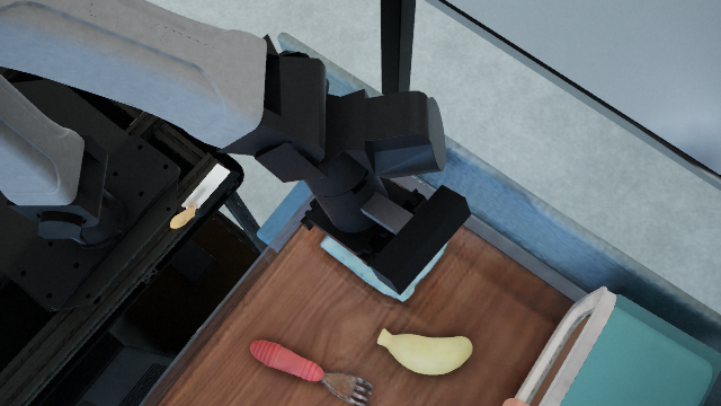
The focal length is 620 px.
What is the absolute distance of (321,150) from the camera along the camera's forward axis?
1.374 ft

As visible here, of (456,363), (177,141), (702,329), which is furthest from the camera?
(177,141)

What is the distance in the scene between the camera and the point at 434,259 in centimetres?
65.9

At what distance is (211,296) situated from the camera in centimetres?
119.3

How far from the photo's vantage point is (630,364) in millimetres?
487

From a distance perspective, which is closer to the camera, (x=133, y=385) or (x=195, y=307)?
(x=133, y=385)

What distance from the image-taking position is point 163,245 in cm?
69.0

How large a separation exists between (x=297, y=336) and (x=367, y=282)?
0.304 feet

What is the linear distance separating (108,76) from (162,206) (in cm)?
36.1

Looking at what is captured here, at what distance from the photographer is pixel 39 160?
0.475m

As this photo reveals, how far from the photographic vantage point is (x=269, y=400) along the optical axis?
0.628m

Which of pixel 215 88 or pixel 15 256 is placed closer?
pixel 215 88

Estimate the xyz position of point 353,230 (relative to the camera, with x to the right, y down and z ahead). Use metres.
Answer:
(-0.006, 0.024, 0.543)

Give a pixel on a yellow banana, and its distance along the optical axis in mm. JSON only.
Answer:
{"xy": [448, 349], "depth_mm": 612}

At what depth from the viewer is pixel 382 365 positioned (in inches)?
25.01

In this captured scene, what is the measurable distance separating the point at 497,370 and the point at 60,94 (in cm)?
59.3

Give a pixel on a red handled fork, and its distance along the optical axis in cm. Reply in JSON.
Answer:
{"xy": [306, 368], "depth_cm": 62.3}

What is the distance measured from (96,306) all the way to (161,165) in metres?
0.170

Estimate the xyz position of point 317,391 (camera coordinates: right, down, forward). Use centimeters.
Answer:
(-4.4, 19.3, 62.9)
